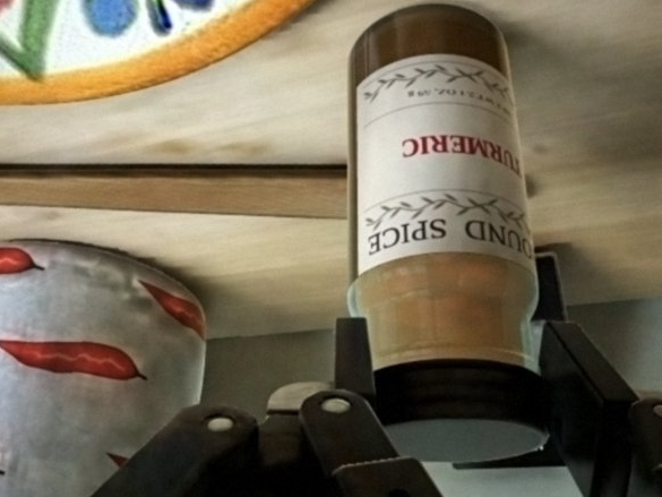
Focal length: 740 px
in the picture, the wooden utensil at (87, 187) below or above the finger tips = above
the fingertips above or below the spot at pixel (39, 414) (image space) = above
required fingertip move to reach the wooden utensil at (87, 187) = 11.6 centimeters left; 1.2 centimeters up; 11.3 centimeters forward
